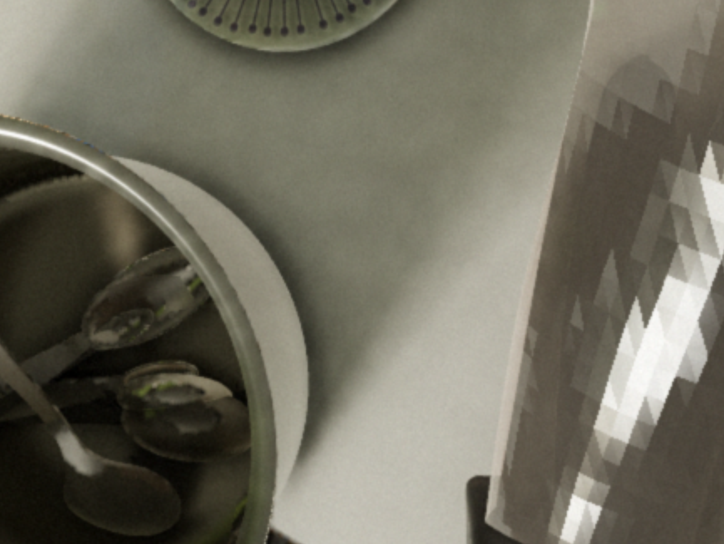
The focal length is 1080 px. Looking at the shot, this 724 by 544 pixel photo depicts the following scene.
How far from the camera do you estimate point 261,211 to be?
0.375 m

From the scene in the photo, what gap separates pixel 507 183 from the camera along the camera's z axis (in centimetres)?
36.3

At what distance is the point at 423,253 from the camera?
36.9 cm

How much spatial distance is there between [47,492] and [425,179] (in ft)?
0.571

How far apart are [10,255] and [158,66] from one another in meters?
0.085

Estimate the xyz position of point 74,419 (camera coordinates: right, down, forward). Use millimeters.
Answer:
(-101, 51, 381)

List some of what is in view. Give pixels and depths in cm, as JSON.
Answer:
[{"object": "metal spoon", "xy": [129, 491], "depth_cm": 35.1}, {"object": "measuring spoons", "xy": [174, 407], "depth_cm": 36.7}]

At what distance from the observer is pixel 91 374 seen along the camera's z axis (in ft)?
1.259

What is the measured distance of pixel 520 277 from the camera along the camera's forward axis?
1.198ft

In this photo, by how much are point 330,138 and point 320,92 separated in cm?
1.6

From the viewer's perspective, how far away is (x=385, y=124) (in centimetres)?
36.7

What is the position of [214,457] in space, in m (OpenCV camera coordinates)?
(-0.050, 0.063, 0.374)

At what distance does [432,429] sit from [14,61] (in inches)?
7.72

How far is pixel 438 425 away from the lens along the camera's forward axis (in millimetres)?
373

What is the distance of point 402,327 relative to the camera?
0.372m
